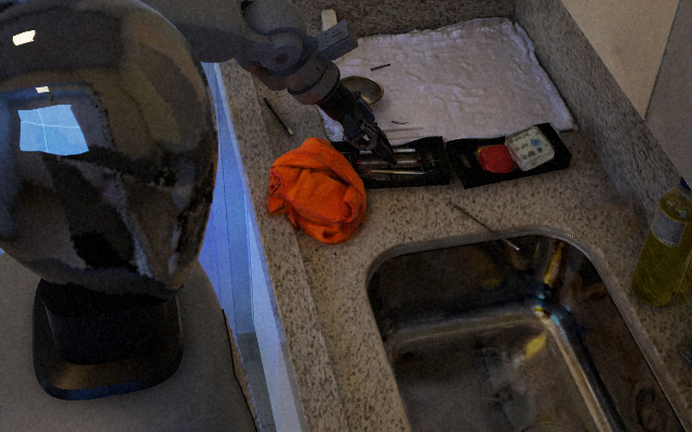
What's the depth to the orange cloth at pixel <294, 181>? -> ~1.45 m
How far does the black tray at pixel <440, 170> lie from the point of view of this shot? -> ~1.54 m
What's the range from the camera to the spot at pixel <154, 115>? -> ~0.58 m
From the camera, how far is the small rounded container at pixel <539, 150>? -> ~1.55 m
